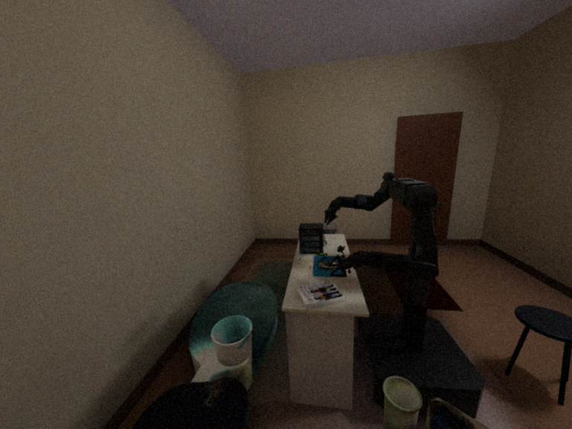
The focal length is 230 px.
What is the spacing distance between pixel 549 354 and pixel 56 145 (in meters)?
3.41

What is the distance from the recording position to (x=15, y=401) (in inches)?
36.29

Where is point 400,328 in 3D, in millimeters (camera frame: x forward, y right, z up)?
(1692, 858, -853)

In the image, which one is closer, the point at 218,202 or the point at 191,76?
the point at 191,76

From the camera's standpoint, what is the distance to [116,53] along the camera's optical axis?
1400 mm

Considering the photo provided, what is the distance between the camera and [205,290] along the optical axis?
2412 millimetres

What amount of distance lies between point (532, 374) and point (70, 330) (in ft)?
9.32

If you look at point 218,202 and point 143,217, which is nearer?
point 143,217

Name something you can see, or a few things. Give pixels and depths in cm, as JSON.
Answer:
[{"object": "white tool tray", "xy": [306, 297], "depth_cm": 128.5}, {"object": "round yellow-green bin", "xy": [394, 388], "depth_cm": 121.9}]

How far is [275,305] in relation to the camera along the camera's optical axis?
82.89 inches

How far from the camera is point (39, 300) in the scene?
3.291 feet

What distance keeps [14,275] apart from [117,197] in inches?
23.25

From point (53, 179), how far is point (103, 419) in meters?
1.35

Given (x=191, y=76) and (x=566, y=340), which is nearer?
(x=566, y=340)

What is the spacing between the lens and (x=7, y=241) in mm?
907

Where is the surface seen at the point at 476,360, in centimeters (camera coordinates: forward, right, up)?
(166.3, 140.4, -108.0)

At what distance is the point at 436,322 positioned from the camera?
1.73m

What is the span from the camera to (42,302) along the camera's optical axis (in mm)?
1014
